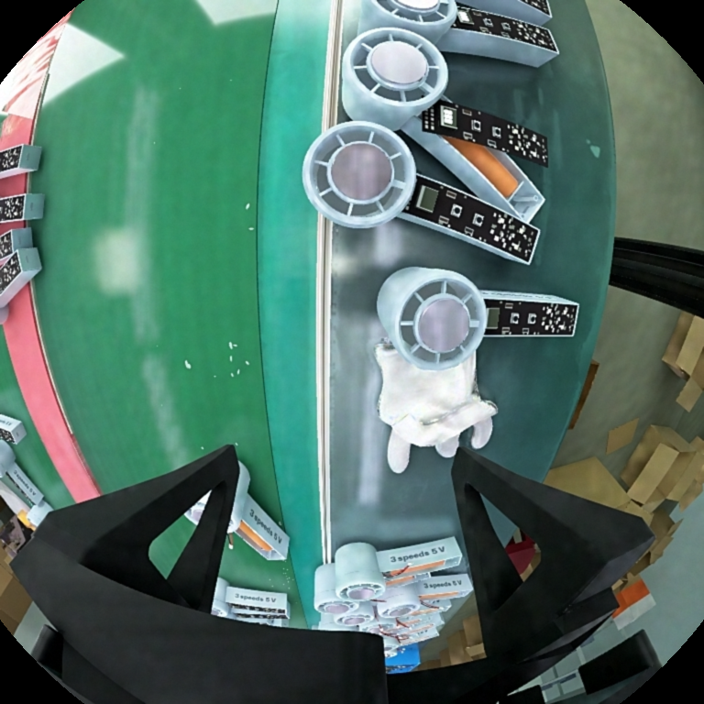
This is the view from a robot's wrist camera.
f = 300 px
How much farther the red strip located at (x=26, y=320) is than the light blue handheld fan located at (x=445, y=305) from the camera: 59 mm.
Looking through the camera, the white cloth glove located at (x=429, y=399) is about 228 mm away.
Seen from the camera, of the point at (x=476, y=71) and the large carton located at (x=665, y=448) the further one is the large carton located at (x=665, y=448).
